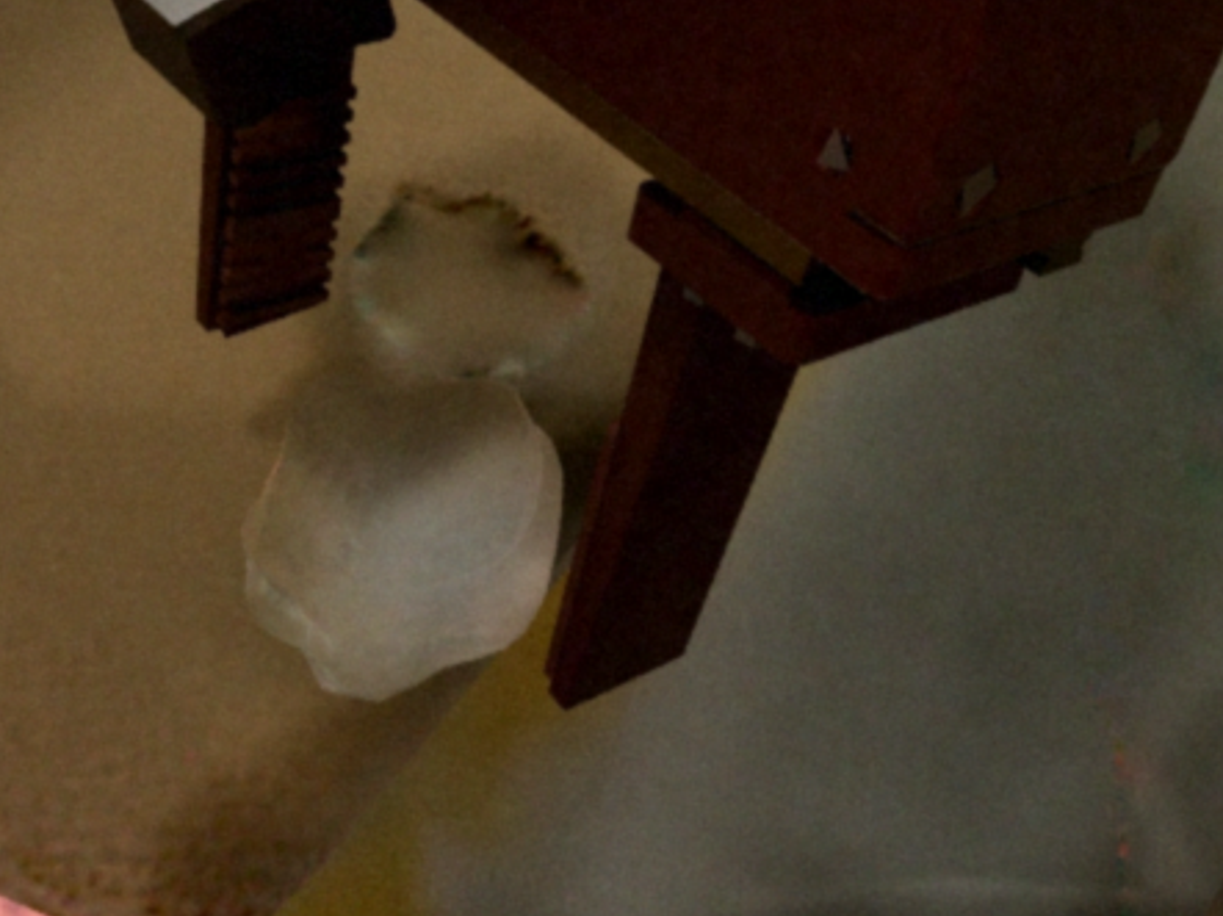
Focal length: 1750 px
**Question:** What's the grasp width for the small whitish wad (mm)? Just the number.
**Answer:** 47

